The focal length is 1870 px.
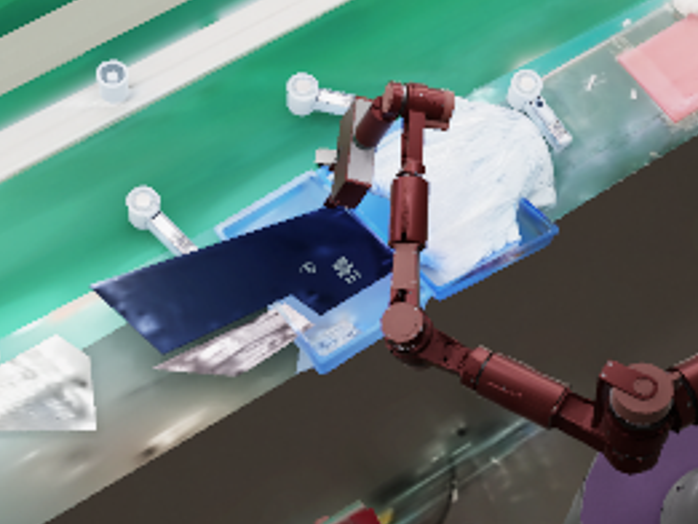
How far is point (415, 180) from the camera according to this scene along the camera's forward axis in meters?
2.820

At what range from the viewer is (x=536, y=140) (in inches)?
128.08

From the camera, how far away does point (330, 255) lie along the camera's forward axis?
3152 mm

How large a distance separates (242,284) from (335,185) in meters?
0.245

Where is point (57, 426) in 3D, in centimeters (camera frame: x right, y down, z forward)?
(-47.4, 26.8, 304.0)

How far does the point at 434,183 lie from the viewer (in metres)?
3.209

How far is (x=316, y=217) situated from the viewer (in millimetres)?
3183

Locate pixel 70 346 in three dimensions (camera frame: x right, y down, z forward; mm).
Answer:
(-462, 140, 3108)

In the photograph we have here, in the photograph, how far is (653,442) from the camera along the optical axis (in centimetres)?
262.6

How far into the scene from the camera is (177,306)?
121.65 inches

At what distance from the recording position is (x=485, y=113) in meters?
3.271

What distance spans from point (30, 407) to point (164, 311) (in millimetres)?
268

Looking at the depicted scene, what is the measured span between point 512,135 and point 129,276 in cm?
70.5

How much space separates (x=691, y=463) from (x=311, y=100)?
3.321ft
